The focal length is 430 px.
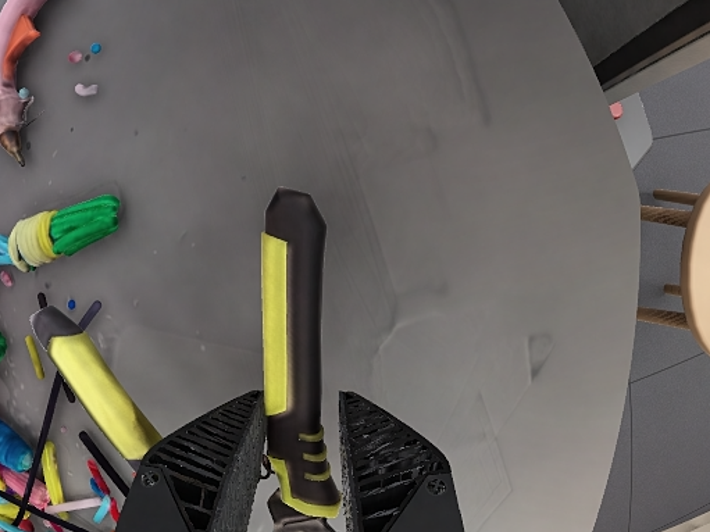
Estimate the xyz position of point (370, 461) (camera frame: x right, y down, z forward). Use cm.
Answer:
(0.4, 5.0, 10.1)

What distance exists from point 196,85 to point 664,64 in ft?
1.182

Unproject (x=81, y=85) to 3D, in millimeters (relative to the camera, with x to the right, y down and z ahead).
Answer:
(-160, -113, 203)

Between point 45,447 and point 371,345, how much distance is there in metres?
0.246

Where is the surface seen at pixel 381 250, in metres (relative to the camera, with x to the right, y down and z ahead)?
(0.013, -0.007, 0.203)

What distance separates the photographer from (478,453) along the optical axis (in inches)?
8.23

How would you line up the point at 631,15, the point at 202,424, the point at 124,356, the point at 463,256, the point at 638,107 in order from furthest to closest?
the point at 638,107 > the point at 631,15 > the point at 124,356 > the point at 463,256 > the point at 202,424

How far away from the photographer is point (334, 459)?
0.216 m

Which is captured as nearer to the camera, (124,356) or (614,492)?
(124,356)

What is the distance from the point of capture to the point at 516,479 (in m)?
0.209

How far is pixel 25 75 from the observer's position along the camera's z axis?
208mm

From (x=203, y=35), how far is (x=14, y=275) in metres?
0.197

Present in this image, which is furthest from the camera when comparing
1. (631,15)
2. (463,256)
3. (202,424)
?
(631,15)

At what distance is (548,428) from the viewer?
0.205 m

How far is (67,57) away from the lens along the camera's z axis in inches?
8.06

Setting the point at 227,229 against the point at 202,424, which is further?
the point at 227,229

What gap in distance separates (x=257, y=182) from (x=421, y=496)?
0.534ft

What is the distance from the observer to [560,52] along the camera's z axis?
185mm

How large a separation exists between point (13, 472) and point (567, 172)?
1.411ft

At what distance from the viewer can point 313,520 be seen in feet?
0.434

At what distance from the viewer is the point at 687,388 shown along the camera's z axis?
922 mm

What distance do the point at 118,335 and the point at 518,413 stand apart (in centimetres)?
23.0
